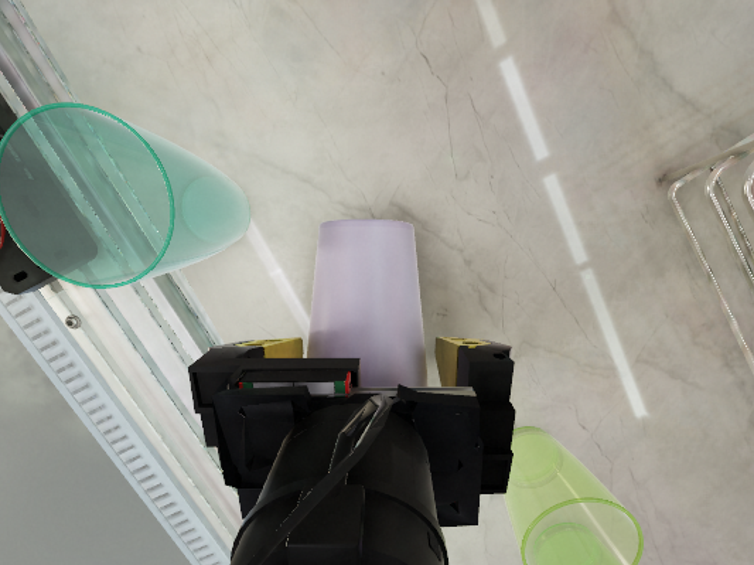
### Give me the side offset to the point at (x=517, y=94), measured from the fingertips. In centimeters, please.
right by 10.2 cm

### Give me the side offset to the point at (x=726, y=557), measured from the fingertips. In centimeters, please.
right by 32.8 cm

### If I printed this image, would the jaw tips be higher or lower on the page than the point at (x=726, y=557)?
higher

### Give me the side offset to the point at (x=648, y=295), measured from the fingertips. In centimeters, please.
right by 21.5 cm

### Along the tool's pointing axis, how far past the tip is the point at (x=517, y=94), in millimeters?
43 mm

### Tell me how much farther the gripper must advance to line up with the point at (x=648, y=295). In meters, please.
0.030 m

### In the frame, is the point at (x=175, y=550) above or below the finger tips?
below

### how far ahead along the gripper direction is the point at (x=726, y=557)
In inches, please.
0.4 in

